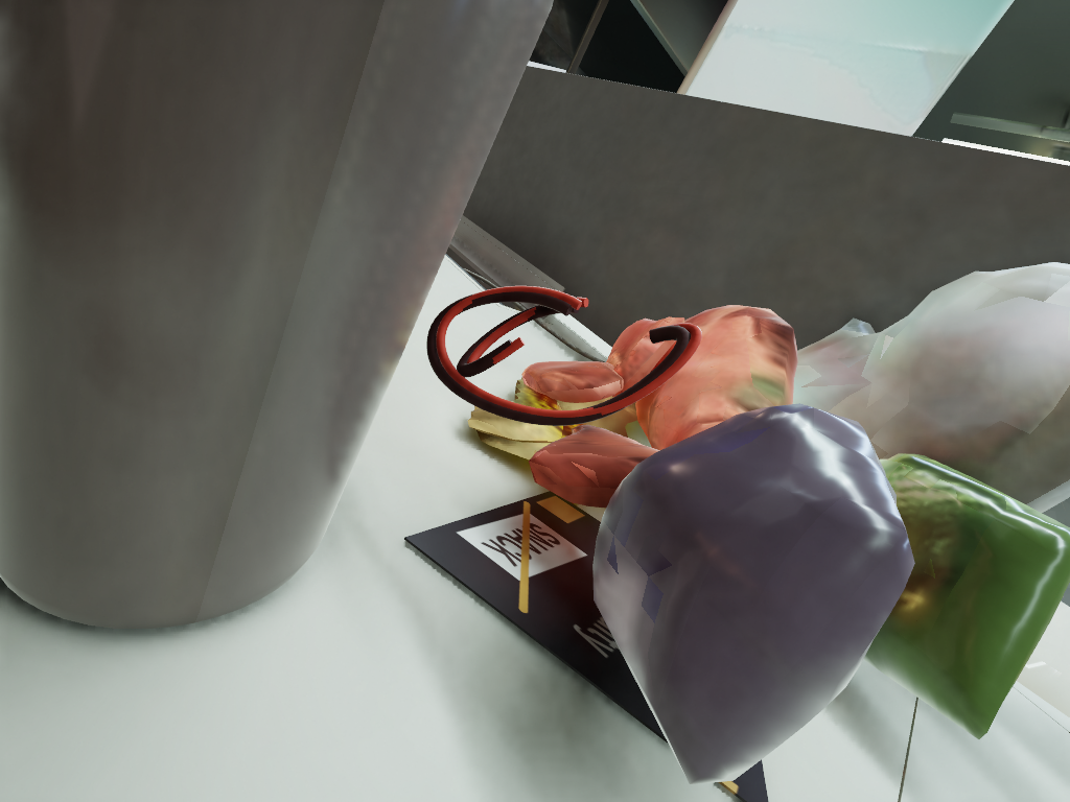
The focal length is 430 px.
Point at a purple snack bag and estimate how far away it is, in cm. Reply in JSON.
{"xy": [801, 580], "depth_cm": 9.7}
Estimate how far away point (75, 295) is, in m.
0.06
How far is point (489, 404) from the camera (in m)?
0.14
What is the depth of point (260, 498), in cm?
8.8
